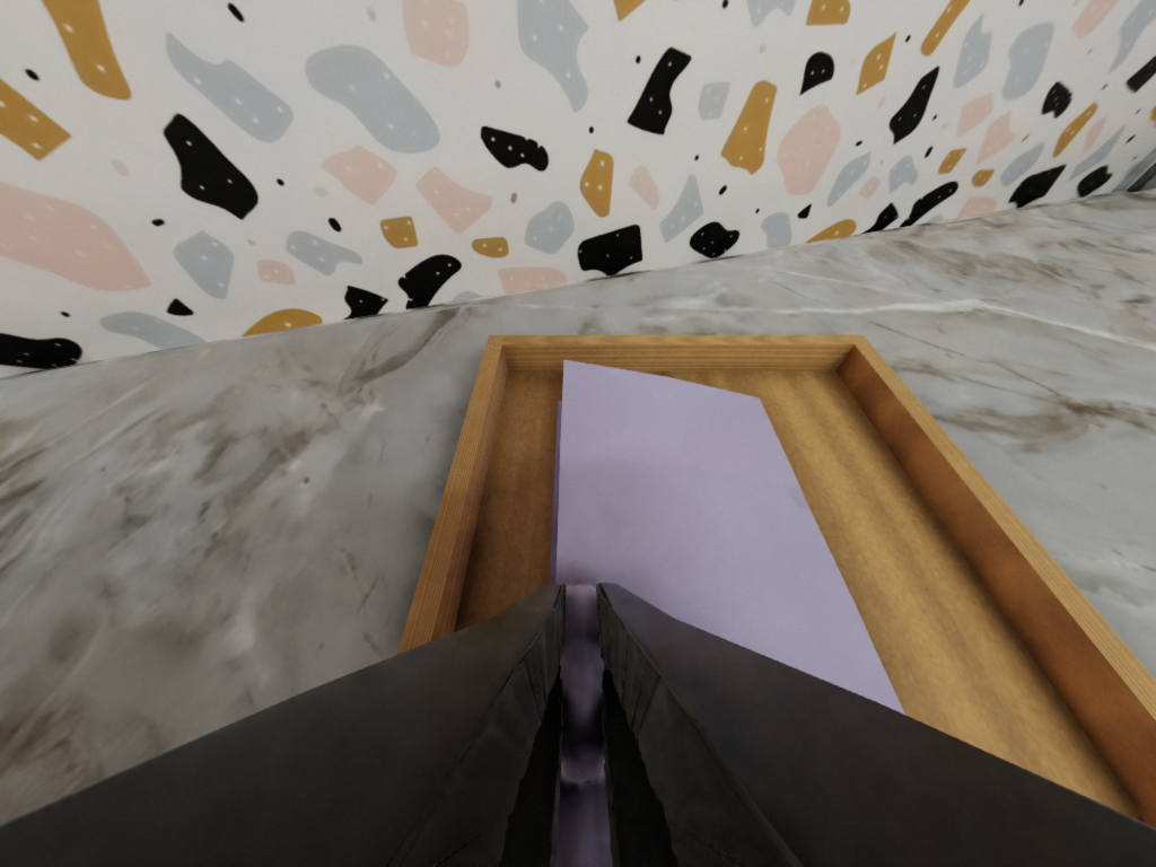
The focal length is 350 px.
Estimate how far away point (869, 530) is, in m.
0.13
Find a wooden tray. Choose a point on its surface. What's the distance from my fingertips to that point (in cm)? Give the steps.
Where the fingertips would meet: pixel (581, 614), depth ≈ 8.0 cm
Wooden tray: pixel (752, 359), depth ≈ 18.0 cm
Forward = object depth - fingertip depth = 18.0 - 8.0 = 10.0 cm
Right of the fingertips ≈ 8.9 cm
Down from the fingertips ≈ -7.9 cm
Distance = sqrt(forward^2 + right^2 + down^2) = sqrt(10.0^2 + 8.9^2 + (-7.9)^2) = 15.5 cm
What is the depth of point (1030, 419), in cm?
17.3
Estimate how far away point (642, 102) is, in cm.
22.9
